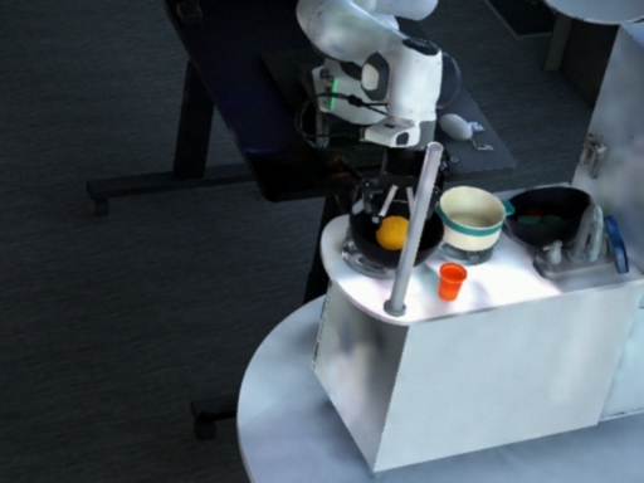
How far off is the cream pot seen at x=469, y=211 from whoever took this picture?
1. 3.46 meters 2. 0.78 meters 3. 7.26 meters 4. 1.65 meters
1
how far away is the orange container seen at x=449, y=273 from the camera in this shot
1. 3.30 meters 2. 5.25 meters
1
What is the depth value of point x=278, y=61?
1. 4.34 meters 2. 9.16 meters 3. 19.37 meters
1
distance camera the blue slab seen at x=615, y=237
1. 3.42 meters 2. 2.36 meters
1
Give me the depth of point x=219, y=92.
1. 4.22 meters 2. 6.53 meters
1
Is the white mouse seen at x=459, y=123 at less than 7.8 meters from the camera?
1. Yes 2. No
1
